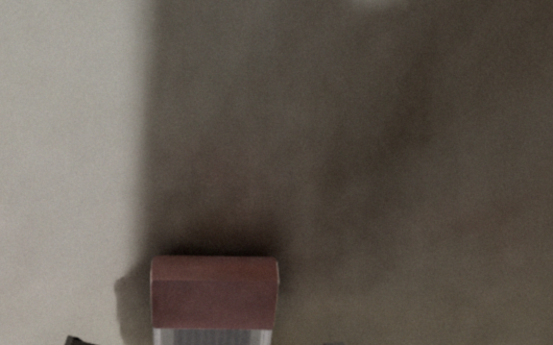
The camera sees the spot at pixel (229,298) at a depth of 5 inches.
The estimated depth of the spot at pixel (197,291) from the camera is 5 inches.
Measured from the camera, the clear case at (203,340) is 5 inches away.
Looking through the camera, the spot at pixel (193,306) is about 5 inches away.
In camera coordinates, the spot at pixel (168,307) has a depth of 5 inches.
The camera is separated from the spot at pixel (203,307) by 5 inches.
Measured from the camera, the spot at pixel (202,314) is 5 inches away.
